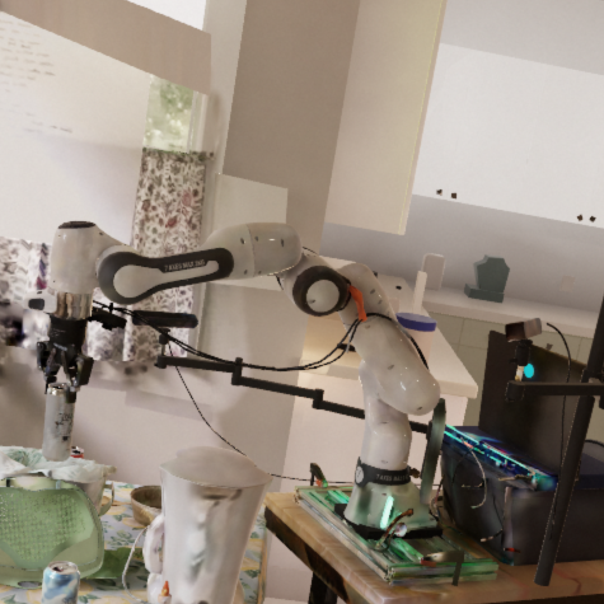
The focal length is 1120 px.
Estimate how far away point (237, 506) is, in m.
2.128
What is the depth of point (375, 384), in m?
2.500
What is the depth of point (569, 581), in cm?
259.3
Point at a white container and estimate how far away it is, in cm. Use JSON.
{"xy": [196, 539], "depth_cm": 213.6}
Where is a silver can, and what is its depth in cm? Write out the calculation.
Pixel: (59, 445)
Opposite edges: (55, 461), (62, 383)
Apparent span = sqrt((62 - 55)^2 + (461 - 383)^2) = 78 px
True span ≈ 15.9 cm
Distance = focal length * true span / apparent span = 1120 * 15.9 / 78 = 228.3 cm
